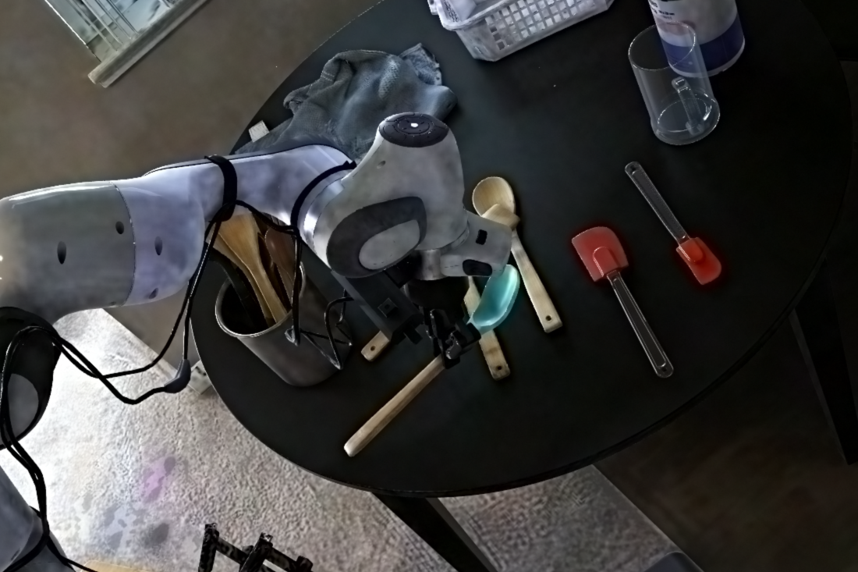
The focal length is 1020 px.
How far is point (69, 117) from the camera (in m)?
2.065
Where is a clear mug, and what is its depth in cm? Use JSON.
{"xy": [692, 98], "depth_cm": 131.2}
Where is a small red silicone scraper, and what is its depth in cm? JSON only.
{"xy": [710, 268], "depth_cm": 129.2}
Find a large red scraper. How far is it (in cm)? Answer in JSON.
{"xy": [594, 253], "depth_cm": 137.9}
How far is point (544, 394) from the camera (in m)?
1.307
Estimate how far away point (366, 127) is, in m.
1.725
